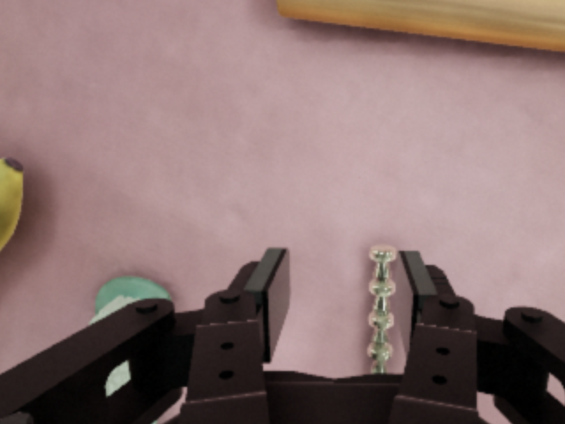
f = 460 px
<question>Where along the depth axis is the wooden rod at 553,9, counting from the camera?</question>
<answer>It's roughly 15.0 cm from the lens.</answer>
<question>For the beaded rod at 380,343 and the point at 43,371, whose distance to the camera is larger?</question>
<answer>Probably the beaded rod at 380,343.</answer>
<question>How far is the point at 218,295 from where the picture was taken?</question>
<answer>The camera is 11.8 cm from the point at 218,295.</answer>
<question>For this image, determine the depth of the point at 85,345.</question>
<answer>Looks like 9.9 cm.</answer>
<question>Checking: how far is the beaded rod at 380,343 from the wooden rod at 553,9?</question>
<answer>Estimated: 14.9 cm.</answer>
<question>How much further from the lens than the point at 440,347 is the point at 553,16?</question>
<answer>Around 7.0 cm deeper.</answer>
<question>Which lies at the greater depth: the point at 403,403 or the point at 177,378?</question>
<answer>The point at 177,378 sits farther back.</answer>
